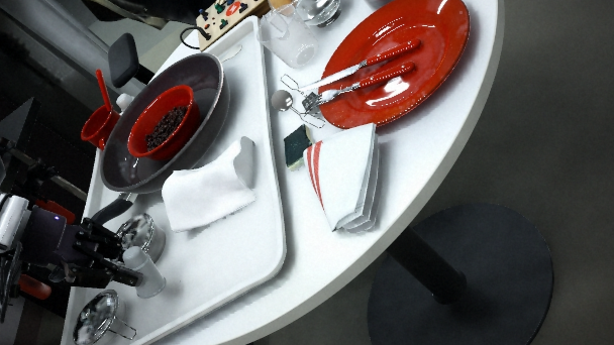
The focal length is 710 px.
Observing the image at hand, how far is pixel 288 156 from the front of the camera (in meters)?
1.065

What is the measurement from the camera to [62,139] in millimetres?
2473

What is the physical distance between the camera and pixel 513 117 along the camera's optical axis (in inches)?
73.34

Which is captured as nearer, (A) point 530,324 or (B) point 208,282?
(B) point 208,282

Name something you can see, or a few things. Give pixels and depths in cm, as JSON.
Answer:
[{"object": "green sponge", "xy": [292, 154], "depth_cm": 106.0}, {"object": "clear plastic measuring cup", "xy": [288, 27], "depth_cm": 114.7}, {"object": "knobbed steel lid", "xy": [99, 313], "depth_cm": 109.2}, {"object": "red handled knife", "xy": [382, 55], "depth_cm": 105.4}, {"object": "grey container", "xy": [150, 274], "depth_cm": 100.8}, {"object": "red bowl", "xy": [143, 122], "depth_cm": 135.4}]

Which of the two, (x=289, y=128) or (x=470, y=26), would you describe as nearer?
(x=470, y=26)

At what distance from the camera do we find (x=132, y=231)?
3.830 ft

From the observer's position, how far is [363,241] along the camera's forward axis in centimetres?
88.6

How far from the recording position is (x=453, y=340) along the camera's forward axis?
1.571 metres

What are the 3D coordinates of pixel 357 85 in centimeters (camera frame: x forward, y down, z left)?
(104.6, -12.9, -7.6)

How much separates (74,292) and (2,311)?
38.1 centimetres

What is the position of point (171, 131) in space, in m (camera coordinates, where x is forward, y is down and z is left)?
(1.324, -0.077, 0.255)

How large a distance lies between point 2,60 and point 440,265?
1.594 metres

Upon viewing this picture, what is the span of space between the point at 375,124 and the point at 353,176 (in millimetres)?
87

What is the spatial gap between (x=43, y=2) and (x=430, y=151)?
2.078 meters

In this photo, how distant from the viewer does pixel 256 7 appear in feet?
4.611

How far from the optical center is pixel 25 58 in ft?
7.597

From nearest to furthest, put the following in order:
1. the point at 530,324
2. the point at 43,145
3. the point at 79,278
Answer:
the point at 79,278 → the point at 530,324 → the point at 43,145
